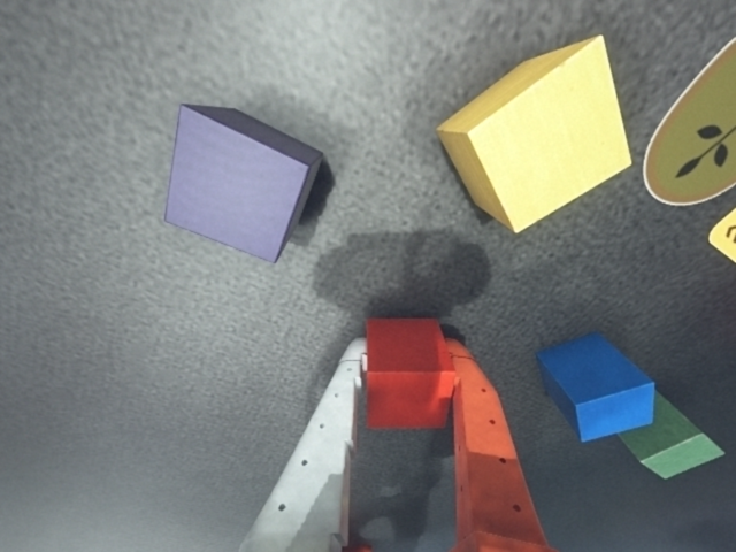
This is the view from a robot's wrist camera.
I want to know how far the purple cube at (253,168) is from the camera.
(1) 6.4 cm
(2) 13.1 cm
1
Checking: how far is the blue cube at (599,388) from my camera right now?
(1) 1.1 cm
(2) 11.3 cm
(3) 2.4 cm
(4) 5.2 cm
2
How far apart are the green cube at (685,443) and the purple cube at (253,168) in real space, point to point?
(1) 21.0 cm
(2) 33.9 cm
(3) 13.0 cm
1
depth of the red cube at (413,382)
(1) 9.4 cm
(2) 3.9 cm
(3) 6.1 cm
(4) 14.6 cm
1
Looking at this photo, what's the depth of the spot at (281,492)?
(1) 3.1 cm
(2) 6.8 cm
2
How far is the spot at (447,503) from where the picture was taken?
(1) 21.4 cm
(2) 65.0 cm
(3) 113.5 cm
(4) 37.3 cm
1
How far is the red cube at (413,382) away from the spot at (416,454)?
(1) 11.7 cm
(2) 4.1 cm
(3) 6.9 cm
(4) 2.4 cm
1
